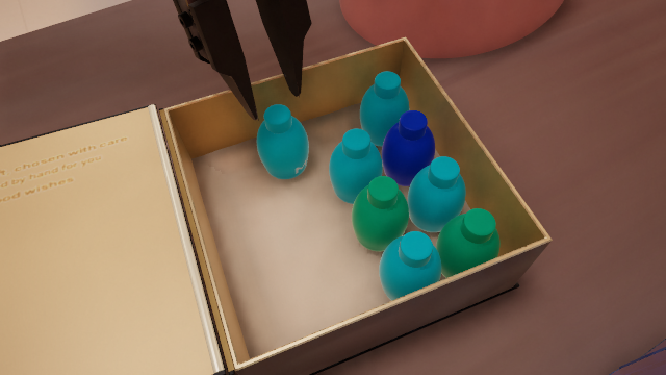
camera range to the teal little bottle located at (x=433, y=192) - 0.209 m
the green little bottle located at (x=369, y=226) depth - 0.207 m
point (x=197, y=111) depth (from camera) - 0.228 m
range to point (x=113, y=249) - 0.176 m
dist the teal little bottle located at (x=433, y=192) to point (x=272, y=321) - 0.093 m
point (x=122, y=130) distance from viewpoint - 0.208 m
